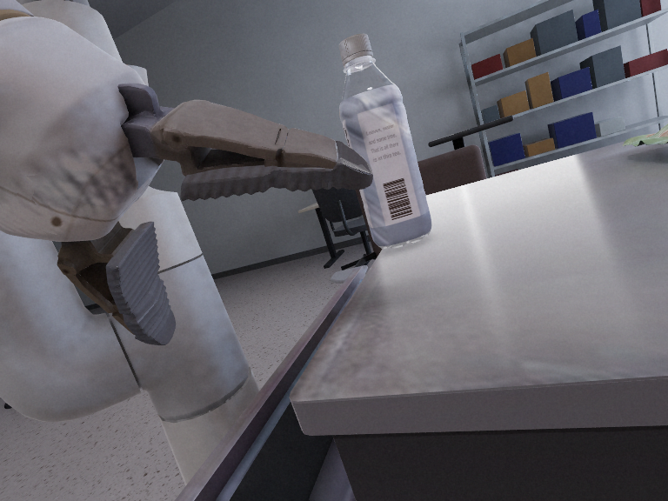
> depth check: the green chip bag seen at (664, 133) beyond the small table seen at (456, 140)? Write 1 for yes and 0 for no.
0
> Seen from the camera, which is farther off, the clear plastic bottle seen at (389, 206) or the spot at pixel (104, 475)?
The spot at pixel (104, 475).
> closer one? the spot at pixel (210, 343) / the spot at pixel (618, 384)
The spot at pixel (618, 384).
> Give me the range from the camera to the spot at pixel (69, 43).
About 5.9 in.
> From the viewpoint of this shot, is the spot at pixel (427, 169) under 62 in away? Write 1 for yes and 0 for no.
1
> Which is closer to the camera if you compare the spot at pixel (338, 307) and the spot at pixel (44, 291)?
The spot at pixel (44, 291).
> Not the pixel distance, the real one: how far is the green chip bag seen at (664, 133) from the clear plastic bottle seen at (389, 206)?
About 12.4 in.
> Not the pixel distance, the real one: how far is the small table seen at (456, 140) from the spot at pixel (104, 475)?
About 82.1 in.
